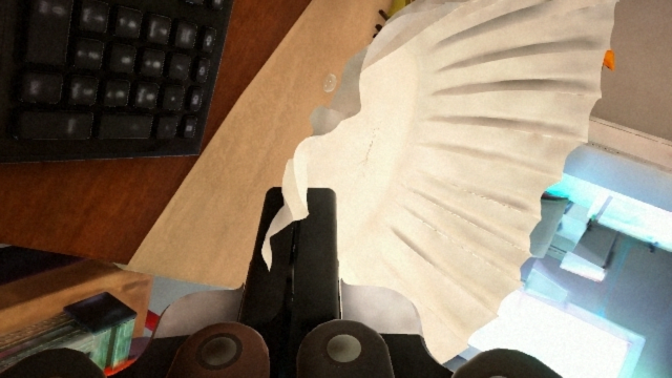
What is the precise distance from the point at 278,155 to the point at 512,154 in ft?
0.997

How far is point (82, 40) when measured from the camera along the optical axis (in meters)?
0.247

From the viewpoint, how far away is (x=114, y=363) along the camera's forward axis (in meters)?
0.394

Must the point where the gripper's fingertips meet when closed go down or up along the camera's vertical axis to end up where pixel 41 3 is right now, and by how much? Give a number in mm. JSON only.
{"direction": "up", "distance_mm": 92}

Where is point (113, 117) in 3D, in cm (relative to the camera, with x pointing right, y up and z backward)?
(-12.4, 4.0, -27.9)

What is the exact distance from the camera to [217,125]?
38.8 cm

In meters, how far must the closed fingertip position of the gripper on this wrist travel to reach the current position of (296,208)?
0.027

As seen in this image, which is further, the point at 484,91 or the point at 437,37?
the point at 484,91

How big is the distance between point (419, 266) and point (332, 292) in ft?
0.426

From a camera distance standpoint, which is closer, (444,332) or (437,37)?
(437,37)

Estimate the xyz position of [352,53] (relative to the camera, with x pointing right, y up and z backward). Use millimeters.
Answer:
(17, 141, -520)

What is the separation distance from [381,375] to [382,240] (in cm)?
13.7

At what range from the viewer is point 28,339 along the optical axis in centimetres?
34.3

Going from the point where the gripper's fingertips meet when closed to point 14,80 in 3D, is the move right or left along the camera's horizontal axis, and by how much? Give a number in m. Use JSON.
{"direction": "left", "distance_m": 0.143}

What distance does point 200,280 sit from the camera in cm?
45.0

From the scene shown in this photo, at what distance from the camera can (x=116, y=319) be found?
37.9cm

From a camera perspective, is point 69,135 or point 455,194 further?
point 69,135

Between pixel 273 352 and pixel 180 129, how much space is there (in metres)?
0.280

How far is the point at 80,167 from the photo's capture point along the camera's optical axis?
0.298 m

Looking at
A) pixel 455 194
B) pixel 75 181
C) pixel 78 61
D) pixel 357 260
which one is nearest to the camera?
pixel 357 260

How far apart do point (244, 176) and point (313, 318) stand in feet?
1.254

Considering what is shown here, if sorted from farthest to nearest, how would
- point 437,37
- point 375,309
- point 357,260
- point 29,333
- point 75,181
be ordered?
point 29,333, point 75,181, point 357,260, point 437,37, point 375,309

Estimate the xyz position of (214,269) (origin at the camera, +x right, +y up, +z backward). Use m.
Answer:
(-0.112, -0.074, -0.461)

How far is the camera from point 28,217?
0.283 m

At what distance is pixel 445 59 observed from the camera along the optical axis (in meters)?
0.174

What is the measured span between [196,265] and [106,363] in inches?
4.05

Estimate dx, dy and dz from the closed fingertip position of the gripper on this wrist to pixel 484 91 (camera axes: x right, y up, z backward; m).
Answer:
(0.062, 0.045, -0.081)
